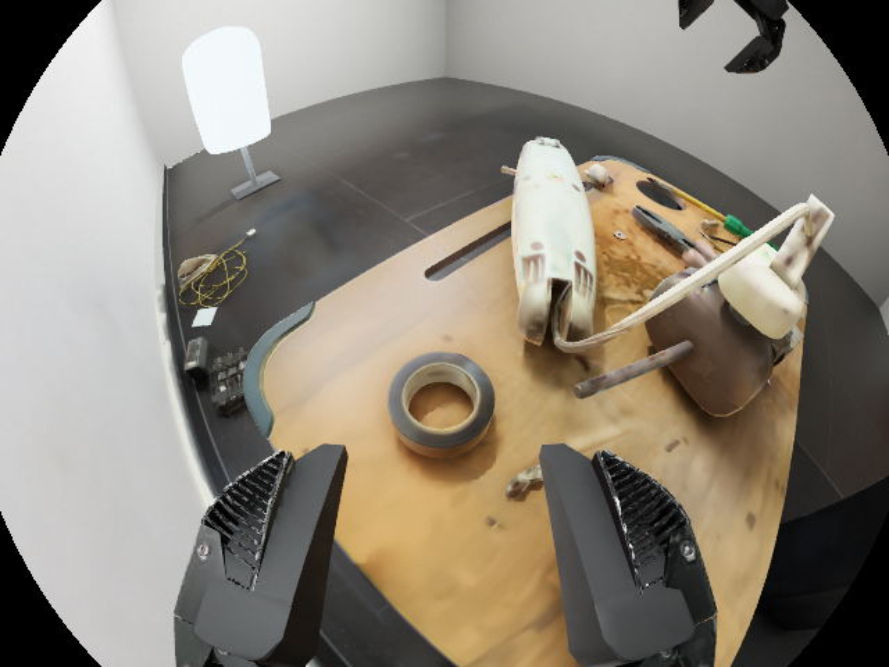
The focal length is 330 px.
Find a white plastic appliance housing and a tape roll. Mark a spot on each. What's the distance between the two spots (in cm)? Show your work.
White plastic appliance housing: pixel (546, 280), depth ≈ 18.4 cm
Tape roll: pixel (456, 371), depth ≈ 18.0 cm
Difference across the image ≈ 7.4 cm
Depth difference = 18.4 - 18.0 = 0.4 cm
Straight-line distance = √(difference across the image² + depth difference²) = √(7.4² + 0.4²) = 7.4 cm
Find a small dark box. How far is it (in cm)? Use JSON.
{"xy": [199, 357], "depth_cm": 72.4}
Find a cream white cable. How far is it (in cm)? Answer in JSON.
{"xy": [741, 250], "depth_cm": 7.9}
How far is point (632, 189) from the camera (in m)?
0.365
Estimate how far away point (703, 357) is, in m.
0.152
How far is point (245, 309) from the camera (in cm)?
91.4
